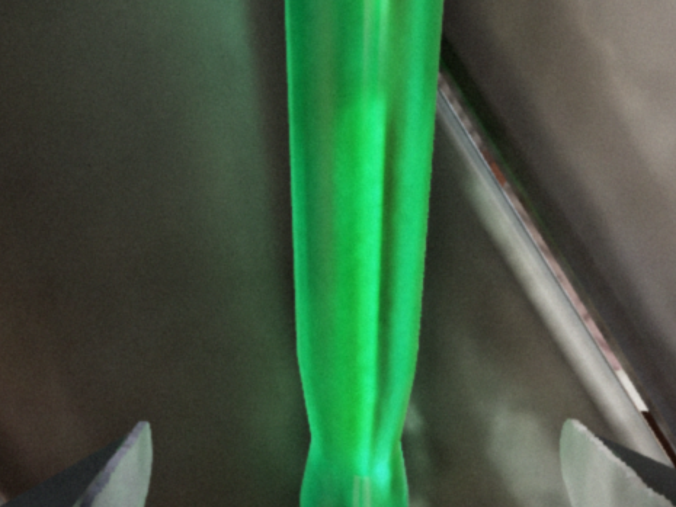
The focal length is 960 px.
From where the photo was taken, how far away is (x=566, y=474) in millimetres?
86

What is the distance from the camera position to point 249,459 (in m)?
0.125

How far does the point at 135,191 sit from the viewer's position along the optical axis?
4.56 inches

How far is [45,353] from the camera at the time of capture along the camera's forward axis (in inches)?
4.76

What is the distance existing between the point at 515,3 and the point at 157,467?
7.3 cm

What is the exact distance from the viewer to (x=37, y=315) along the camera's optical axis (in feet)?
0.393

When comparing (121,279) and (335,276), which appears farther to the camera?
(121,279)

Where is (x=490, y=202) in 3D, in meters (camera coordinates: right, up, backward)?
(0.018, 0.006, -0.116)

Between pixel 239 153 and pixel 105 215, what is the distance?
0.018m

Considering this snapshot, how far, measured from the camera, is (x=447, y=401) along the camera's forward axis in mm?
123

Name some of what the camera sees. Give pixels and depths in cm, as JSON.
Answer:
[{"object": "green handled screwdriver", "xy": [371, 82], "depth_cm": 8.9}]

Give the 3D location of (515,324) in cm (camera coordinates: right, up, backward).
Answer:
(2.2, -0.9, -12.0)

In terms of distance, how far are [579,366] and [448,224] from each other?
0.082 ft

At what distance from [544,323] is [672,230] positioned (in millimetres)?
19

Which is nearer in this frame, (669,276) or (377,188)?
(377,188)

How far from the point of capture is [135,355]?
12.1 cm

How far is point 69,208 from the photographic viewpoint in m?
0.116
